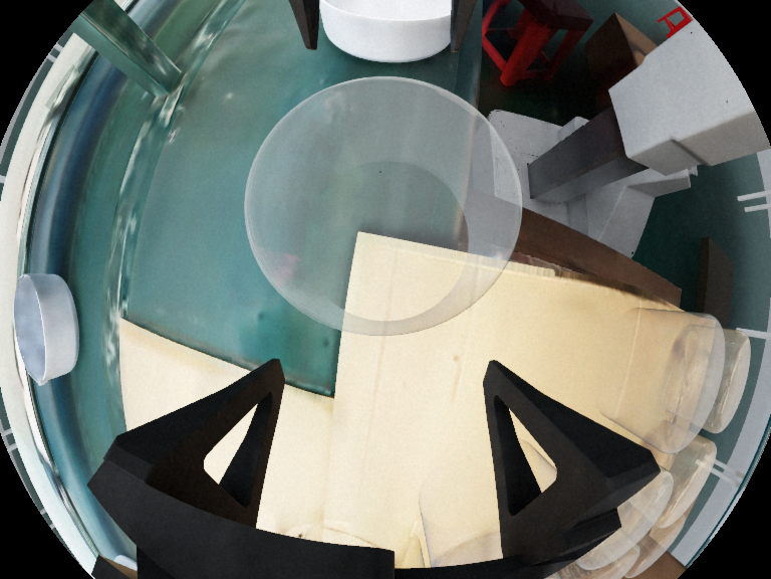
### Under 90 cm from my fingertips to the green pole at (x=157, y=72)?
yep

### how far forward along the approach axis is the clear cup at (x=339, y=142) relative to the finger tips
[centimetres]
about 7.0 cm

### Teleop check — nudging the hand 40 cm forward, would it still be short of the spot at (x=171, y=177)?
nope

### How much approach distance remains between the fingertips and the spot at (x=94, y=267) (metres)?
about 0.142 m

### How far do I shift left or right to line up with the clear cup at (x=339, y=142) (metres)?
left: 0.025 m

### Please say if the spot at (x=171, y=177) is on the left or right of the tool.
left

